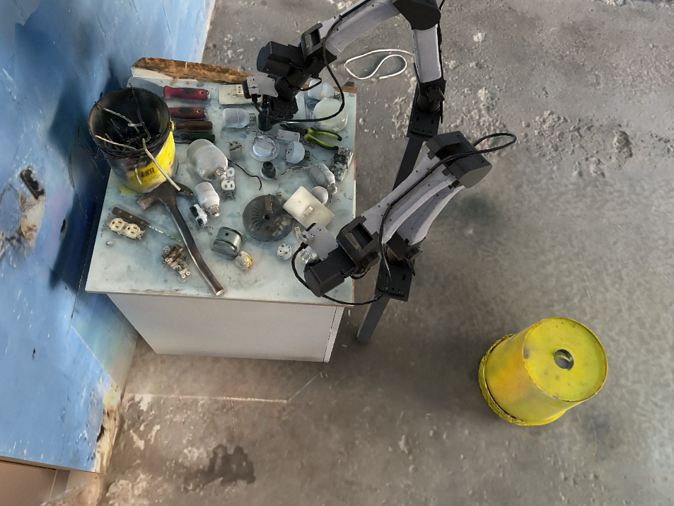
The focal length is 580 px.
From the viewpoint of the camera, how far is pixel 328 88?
5.032 ft

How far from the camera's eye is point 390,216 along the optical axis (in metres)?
1.050

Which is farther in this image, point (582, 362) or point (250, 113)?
point (582, 362)

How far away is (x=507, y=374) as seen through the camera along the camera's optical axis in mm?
1812

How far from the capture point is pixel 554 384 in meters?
1.692

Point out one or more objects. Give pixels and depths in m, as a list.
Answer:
- cream double outlet [131, 233]: 1.348 m
- large white bulb [204, 158]: 1.371 m
- grey domed block [233, 239]: 1.343 m
- dark grey round disc [263, 227]: 1.395 m
- yellow bucket [540, 353]: 1.726 m

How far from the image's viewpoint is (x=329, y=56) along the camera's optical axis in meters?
1.293

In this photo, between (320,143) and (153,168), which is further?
(320,143)

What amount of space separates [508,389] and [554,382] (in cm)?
17.3

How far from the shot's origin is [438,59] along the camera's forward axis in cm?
138.1

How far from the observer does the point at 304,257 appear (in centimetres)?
134.3

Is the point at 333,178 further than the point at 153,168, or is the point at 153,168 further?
the point at 333,178

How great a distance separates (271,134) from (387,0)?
0.476 meters

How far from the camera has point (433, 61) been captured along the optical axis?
1.383 meters

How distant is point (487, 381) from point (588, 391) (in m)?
0.352

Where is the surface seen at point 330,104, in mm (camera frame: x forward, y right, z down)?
(1515, -17, -389)

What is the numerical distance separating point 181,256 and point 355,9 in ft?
2.187

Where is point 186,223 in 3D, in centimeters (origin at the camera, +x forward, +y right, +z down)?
(137.9, -35.9, -6.9)
